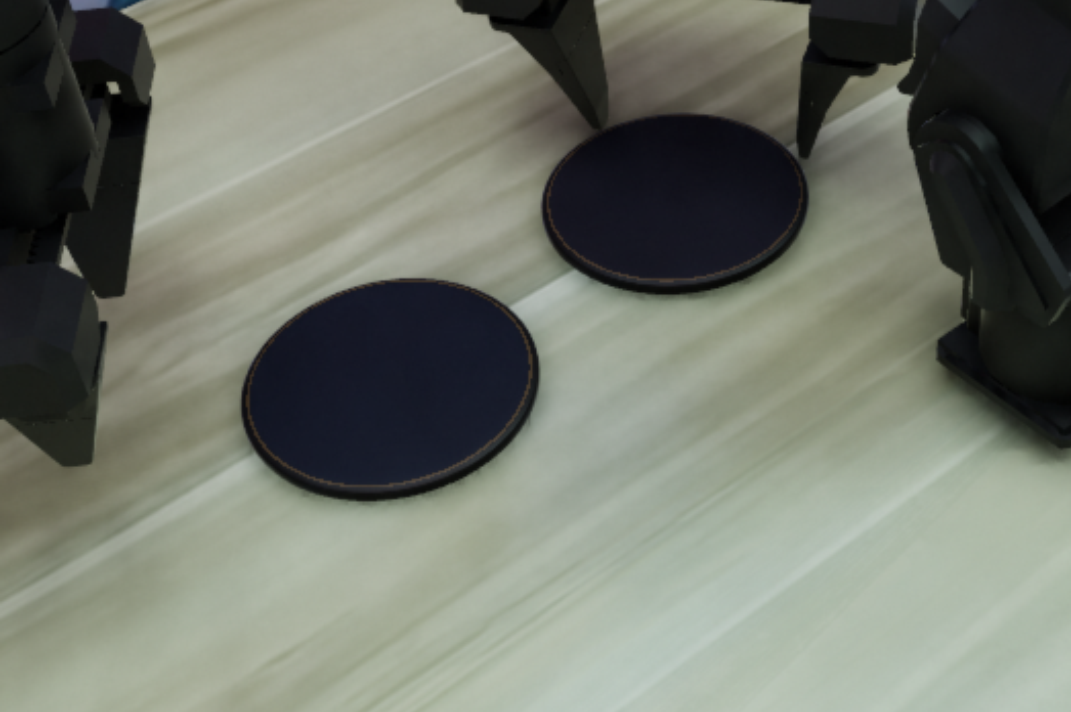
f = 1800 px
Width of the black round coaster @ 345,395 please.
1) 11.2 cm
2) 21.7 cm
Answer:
1
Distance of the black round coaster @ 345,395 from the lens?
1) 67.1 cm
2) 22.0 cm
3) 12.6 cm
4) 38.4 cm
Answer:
1
